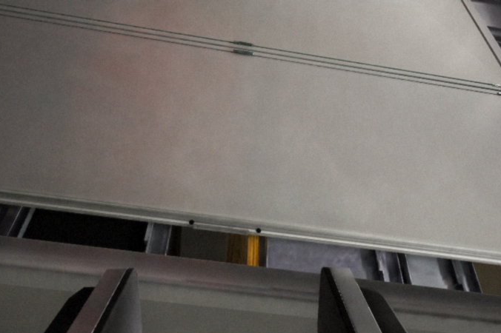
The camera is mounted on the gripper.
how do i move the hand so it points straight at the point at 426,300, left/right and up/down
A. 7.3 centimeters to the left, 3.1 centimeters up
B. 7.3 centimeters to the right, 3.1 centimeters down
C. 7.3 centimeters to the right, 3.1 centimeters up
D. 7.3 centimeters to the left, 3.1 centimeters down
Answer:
B
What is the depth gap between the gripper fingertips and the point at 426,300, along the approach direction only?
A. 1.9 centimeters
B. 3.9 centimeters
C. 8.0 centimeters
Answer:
B
